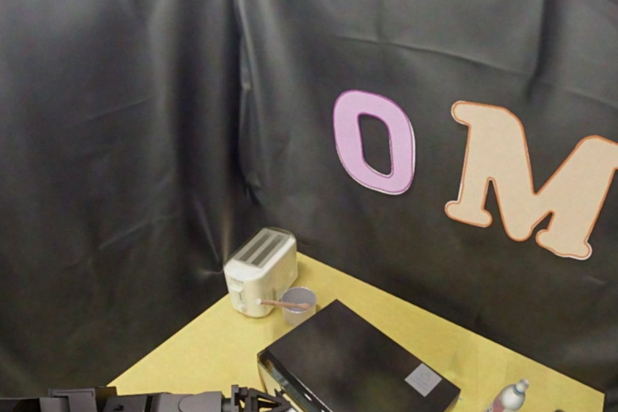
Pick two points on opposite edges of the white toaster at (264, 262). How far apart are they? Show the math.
Physical size ≈ 28.2 cm
Opposite edges: (232, 305), (289, 232)
Size in pixels = sqrt((289 - 232)^2 + (305 - 232)^2) = 93 px
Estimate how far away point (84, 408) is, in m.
0.567
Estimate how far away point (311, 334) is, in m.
0.699
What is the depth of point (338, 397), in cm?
57.7
